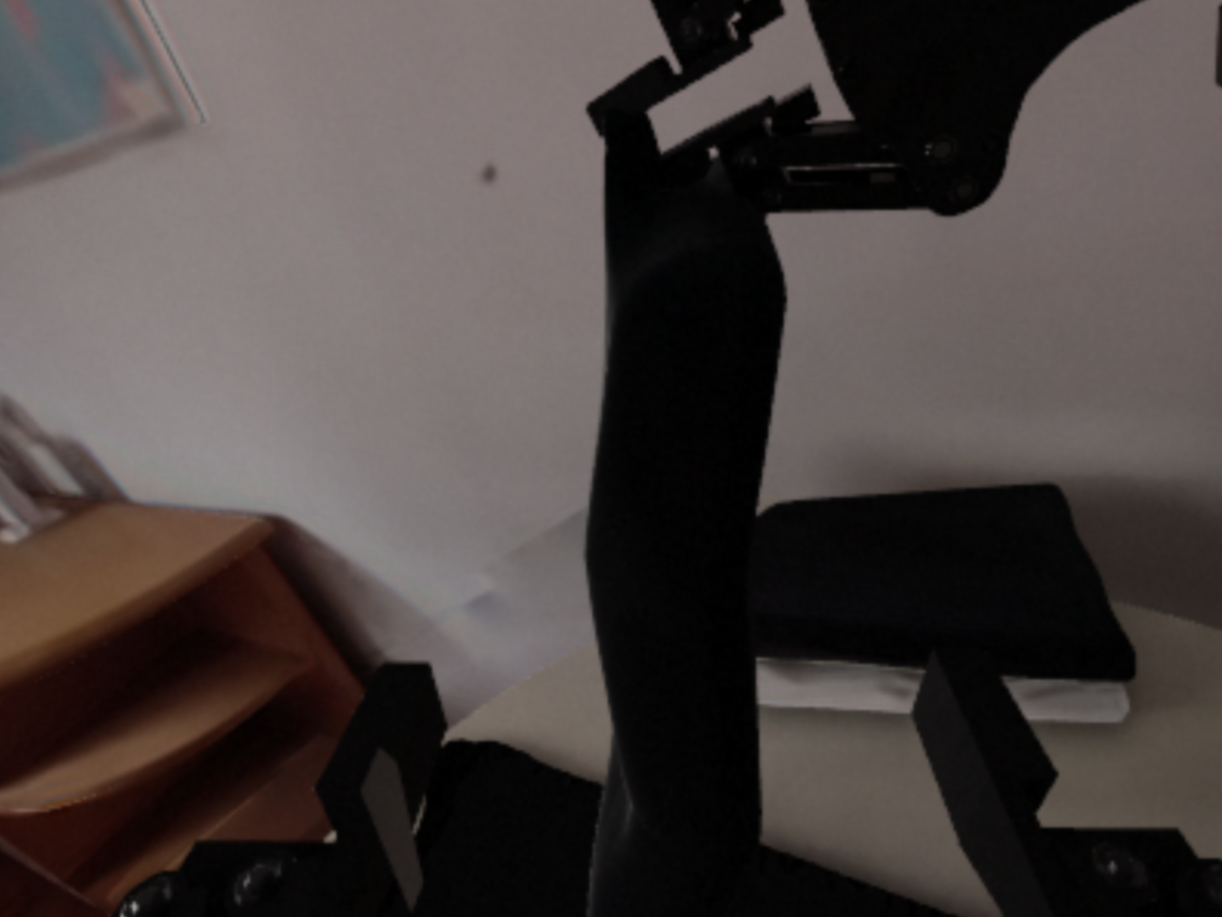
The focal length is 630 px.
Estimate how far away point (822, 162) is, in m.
0.142
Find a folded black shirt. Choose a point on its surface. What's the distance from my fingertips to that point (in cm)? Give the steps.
Where the fingertips would meet: pixel (678, 691), depth ≈ 9.3 cm
Folded black shirt: pixel (671, 693), depth ≈ 14.9 cm
Forward = object depth - fingertip depth = 14.9 - 9.3 = 5.6 cm
Right of the fingertips ≈ -0.1 cm
Down from the fingertips ≈ 2.3 cm
Straight-line distance = sqrt(forward^2 + right^2 + down^2) = sqrt(5.6^2 + (-0.1)^2 + 2.3^2) = 6.1 cm
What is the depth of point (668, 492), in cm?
12.4
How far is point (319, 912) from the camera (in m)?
0.064
